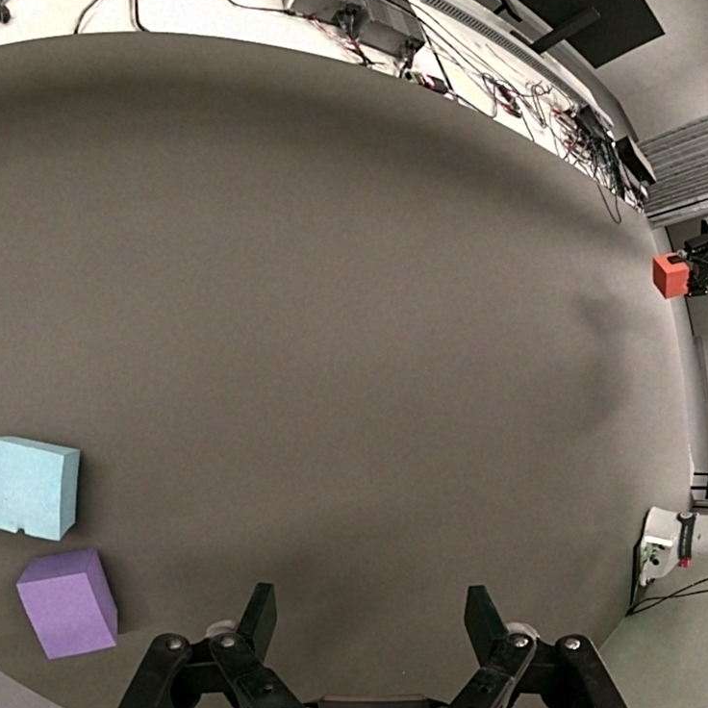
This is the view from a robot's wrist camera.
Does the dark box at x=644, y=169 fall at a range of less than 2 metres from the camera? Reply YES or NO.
YES
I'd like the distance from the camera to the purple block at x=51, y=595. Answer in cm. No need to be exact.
17 centimetres, roughly.
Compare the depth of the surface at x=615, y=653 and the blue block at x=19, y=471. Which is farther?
I think the surface at x=615, y=653.
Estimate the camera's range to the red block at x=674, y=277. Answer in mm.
It's roughly 554 millimetres from the lens.
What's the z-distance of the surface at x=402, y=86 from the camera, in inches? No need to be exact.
About 21 inches from the camera.
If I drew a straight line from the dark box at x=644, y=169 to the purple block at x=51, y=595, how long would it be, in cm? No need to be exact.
About 182 centimetres.
